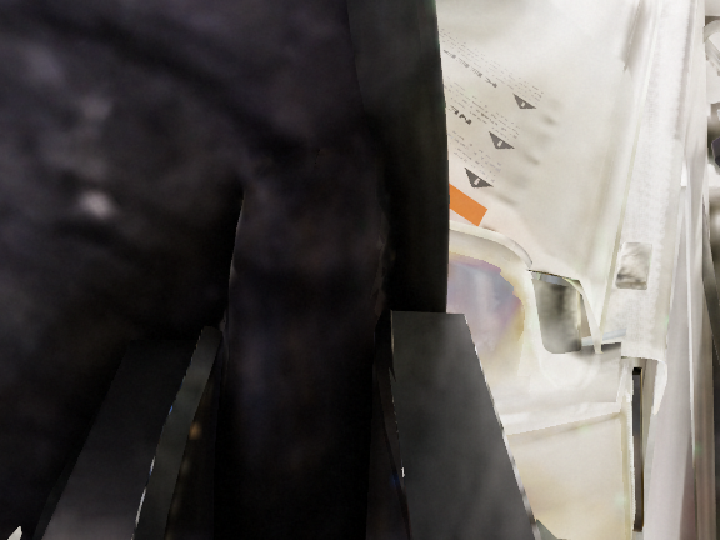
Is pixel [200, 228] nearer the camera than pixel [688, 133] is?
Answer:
yep
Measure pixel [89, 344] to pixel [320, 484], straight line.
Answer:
Roughly 1.8 centimeters.
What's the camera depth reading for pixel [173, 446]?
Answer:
Close to 6.2 centimeters.
